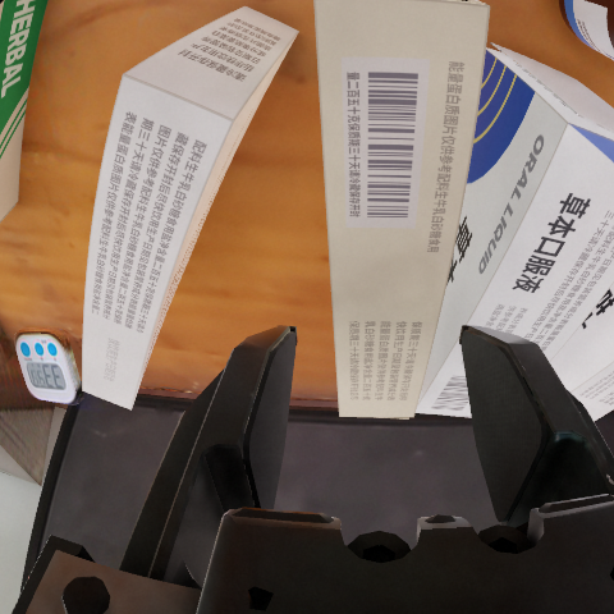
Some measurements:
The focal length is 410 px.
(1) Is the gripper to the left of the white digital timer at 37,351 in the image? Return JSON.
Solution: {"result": false}
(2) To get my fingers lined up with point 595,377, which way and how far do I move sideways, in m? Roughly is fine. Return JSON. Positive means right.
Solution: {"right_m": 0.11}
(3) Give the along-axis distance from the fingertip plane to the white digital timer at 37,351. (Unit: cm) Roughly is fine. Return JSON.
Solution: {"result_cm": 14}
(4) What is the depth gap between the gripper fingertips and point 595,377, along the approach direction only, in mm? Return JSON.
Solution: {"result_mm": 43}
